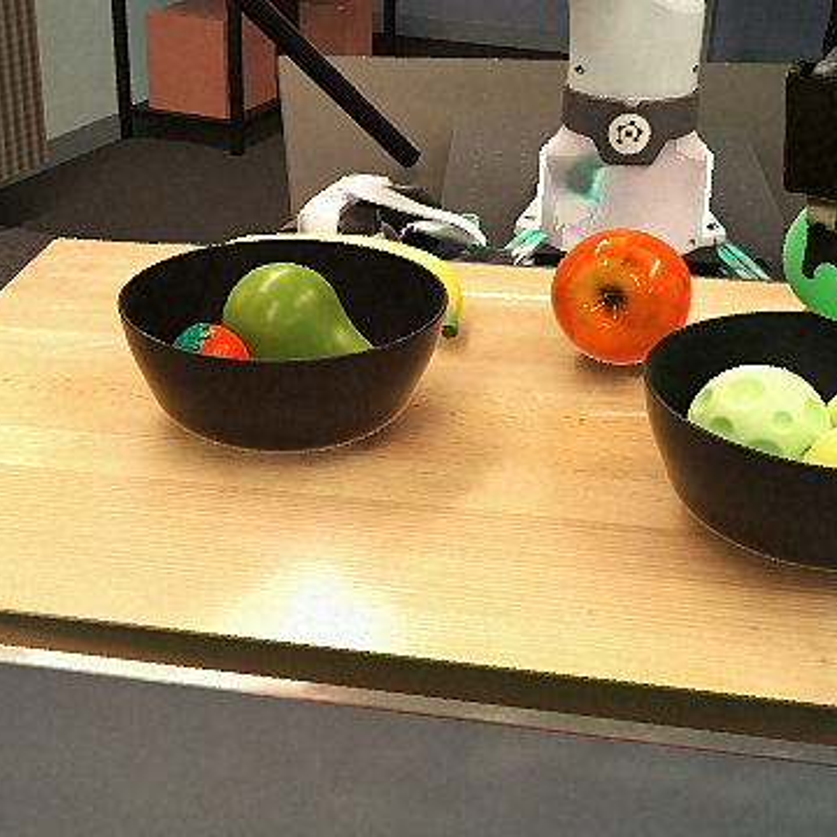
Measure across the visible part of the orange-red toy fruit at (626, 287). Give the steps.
Real size: about 7.5 cm
Edge pixels: (567, 337), (673, 248)
Apparent size = sqrt((673 - 567)^2 + (337 - 248)^2) = 138 px
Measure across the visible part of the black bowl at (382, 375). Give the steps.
Real size: about 15.2 cm
Edge pixels: (128, 346), (436, 346)
Apparent size = 436 - 128 = 308 px
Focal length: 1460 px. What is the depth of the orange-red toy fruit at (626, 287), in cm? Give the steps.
Depth = focal length * real size / apparent size = 1460 * 7.5 / 138 = 79.3 cm
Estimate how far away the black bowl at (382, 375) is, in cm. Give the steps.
Depth = focal length * real size / apparent size = 1460 * 15.2 / 308 = 72.1 cm
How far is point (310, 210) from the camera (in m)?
1.269
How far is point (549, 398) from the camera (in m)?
0.792
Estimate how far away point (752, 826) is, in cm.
57.4
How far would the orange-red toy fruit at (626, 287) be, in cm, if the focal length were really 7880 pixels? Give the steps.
Depth = focal length * real size / apparent size = 7880 * 7.5 / 138 = 428.3 cm
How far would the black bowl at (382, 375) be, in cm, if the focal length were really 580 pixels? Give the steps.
Depth = focal length * real size / apparent size = 580 * 15.2 / 308 = 28.6 cm
